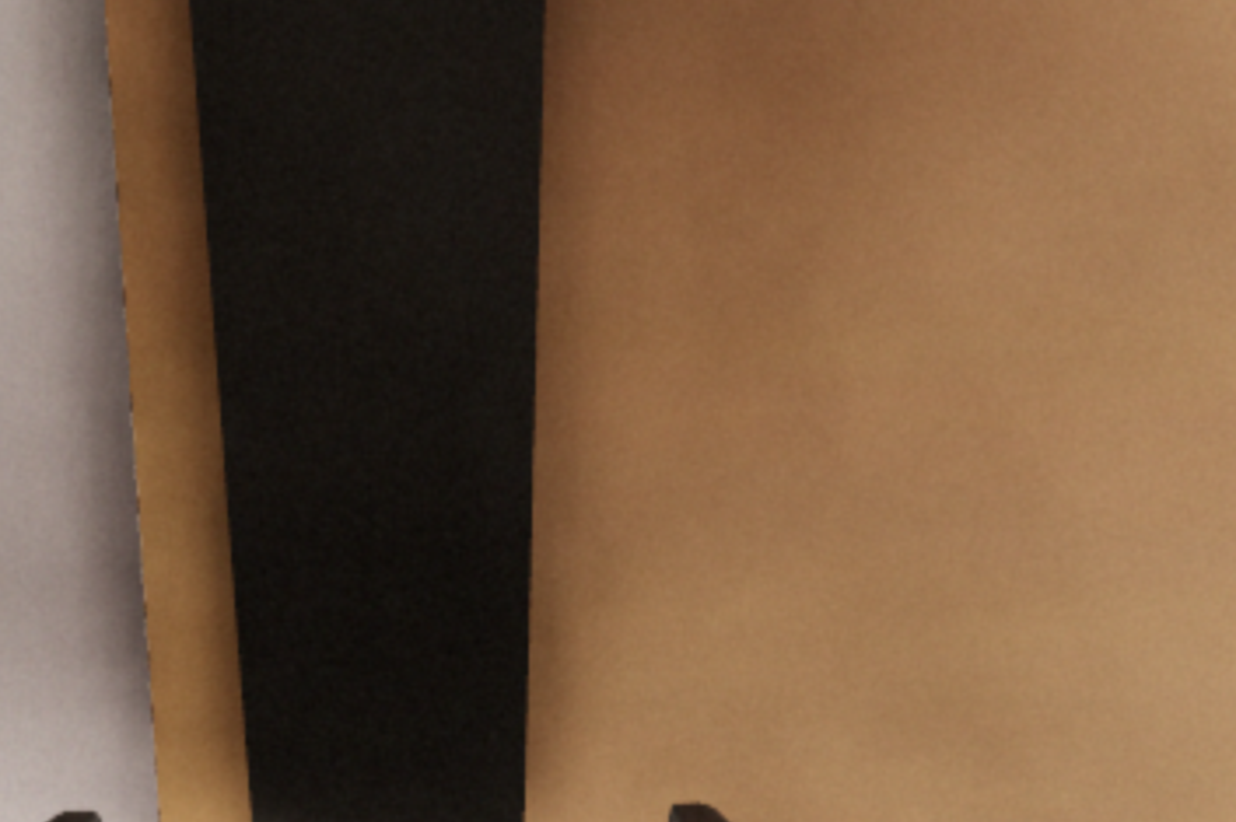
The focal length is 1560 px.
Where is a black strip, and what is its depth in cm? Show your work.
Location: (334, 187)
Opposite edges: (213, 335), (534, 335)
Size in pixels = 534 - 213 = 321 px
Physical size ≈ 2.4 cm
Distance = focal length * physical size / size in pixels = 1560 * 2.4 / 321 = 11.7 cm
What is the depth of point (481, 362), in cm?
11.7
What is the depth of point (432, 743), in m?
0.133
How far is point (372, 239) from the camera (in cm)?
11.3
